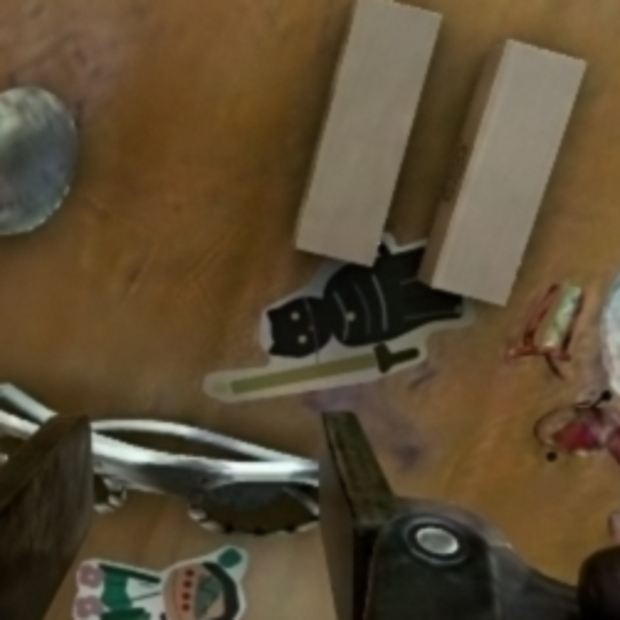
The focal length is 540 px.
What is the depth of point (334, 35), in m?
0.17
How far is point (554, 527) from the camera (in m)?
0.19
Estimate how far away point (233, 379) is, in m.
0.18
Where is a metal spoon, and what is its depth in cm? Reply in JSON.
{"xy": [11, 186], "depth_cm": 17.4}
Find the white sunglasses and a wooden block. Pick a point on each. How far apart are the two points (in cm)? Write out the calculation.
White sunglasses: pixel (226, 505), depth ~ 16.8 cm
Wooden block: pixel (329, 223), depth ~ 16.3 cm
Difference in the image plane ~ 9.2 cm
Depth difference = 16.8 - 16.3 = 0.5 cm
Total distance = sqrt(difference in the image plane**2 + depth difference**2) = sqrt(9.2**2 + 0.5**2) = 9.2 cm
